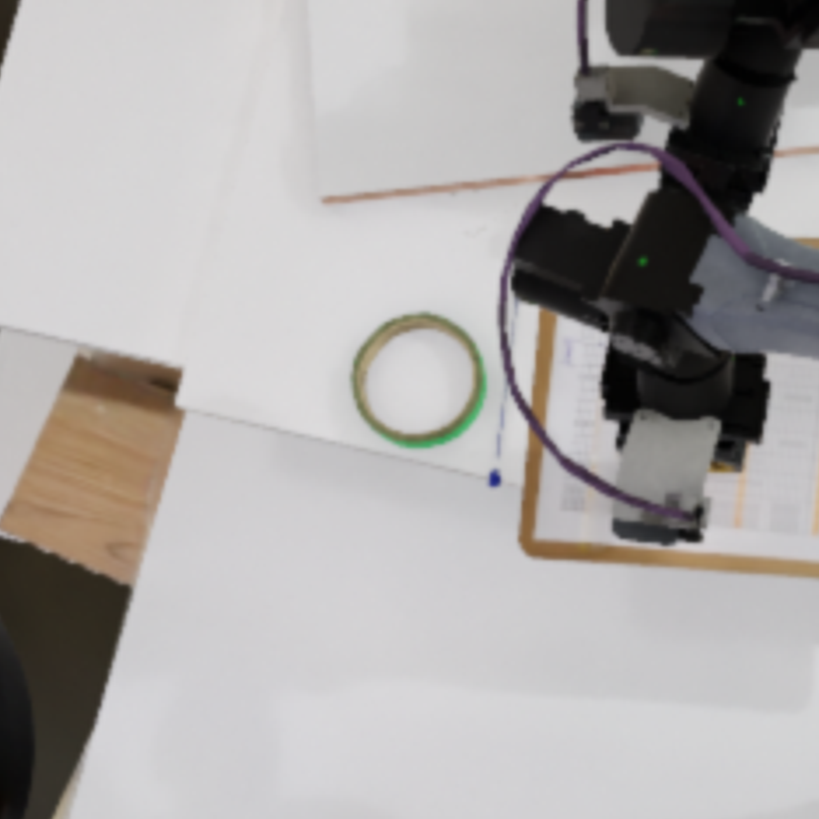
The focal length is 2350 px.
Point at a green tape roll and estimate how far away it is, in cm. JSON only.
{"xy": [425, 323], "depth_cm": 158.2}
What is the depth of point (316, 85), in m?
1.611
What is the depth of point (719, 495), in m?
1.555
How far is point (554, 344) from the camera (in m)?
1.582
